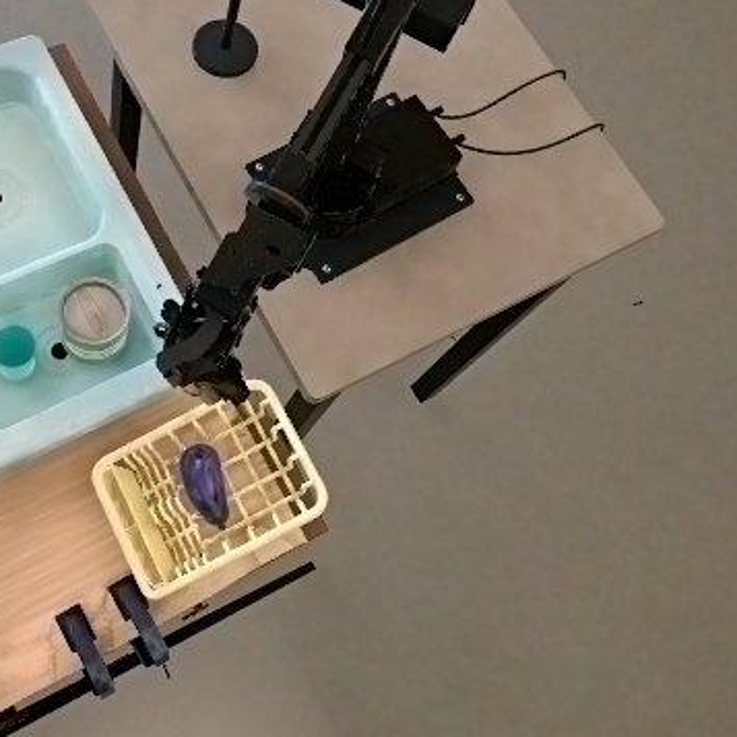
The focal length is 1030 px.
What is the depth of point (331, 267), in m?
1.074
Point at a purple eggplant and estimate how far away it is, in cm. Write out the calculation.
Pixel: (199, 473)
Endpoints: (195, 444), (211, 524)
Apparent size = √((211 − 195)² + (524 − 444)²) = 82 px
True size ≈ 7.2 cm
Depth = focal length × true size / apparent size = 1030 × 7.2 / 82 = 90.4 cm
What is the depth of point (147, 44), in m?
1.164
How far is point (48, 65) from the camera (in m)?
1.018
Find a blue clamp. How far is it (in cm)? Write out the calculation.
Pixel: (124, 591)
Endpoints: (119, 580), (158, 666)
Apparent size = √((158 − 119)² + (666 − 580)²) = 94 px
True size ≈ 8.1 cm
Depth = focal length × true size / apparent size = 1030 × 8.1 / 94 = 88.8 cm
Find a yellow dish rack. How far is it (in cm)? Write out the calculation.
Pixel: (116, 500)
Endpoints: (115, 536), (300, 439)
Apparent size = √((300 − 115)² + (536 − 439)²) = 209 px
True size ≈ 18.1 cm
Depth = focal length × true size / apparent size = 1030 × 18.1 / 209 = 89.2 cm
